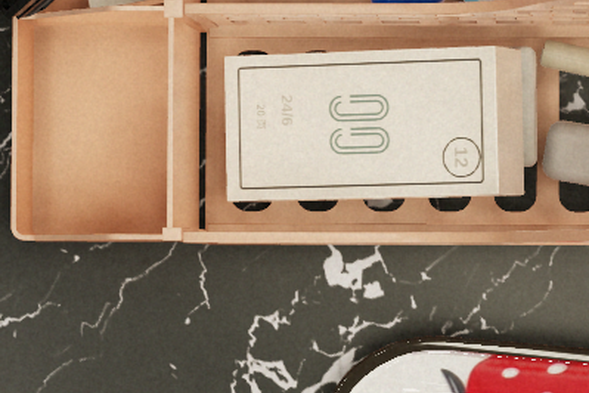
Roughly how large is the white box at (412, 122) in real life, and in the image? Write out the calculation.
Physical size ≈ 10.9 cm
Opposite edges: (225, 127), (522, 120)
Size in pixels = √((522 - 225)² + (127 - 120)²) = 297 px
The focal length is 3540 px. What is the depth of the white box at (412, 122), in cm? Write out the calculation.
Depth = focal length · physical size / size in pixels = 3540 · 10.9 / 297 = 129.9 cm
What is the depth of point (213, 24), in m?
1.300
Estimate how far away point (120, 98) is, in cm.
132.3
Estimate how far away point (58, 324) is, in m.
1.323
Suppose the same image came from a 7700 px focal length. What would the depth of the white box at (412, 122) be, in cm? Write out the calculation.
Depth = focal length · physical size / size in pixels = 7700 · 10.9 / 297 = 282.6 cm
